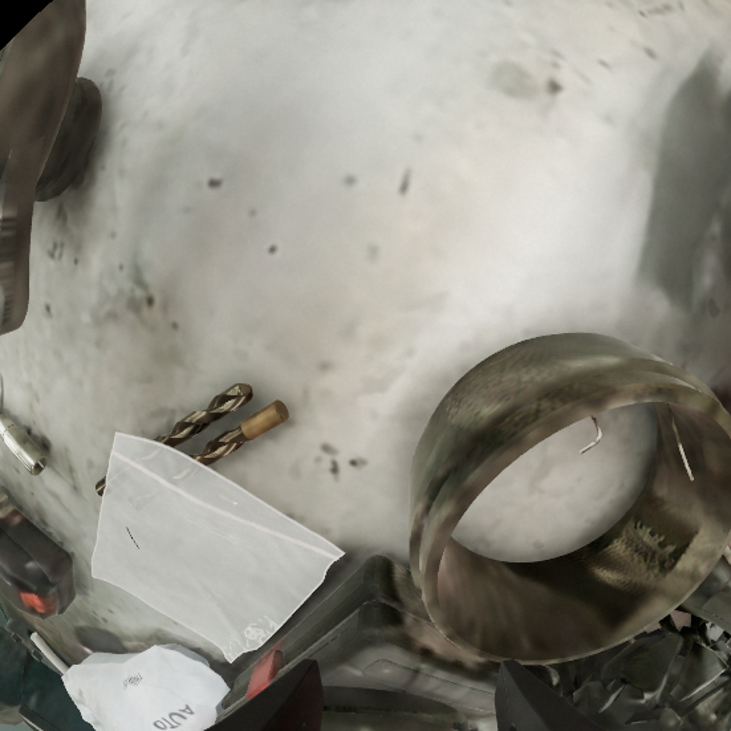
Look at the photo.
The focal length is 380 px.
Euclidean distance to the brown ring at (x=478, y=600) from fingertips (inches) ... 2.6
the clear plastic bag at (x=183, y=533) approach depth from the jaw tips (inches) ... 3.2
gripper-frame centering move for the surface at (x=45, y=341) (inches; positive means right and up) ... [-6.8, +3.4]
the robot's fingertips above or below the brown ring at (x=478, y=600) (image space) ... below
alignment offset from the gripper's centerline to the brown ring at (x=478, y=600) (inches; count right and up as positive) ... [+1.0, -0.8]
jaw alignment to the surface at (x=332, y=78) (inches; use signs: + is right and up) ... [-1.0, +6.5]
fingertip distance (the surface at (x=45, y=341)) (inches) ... 8.0
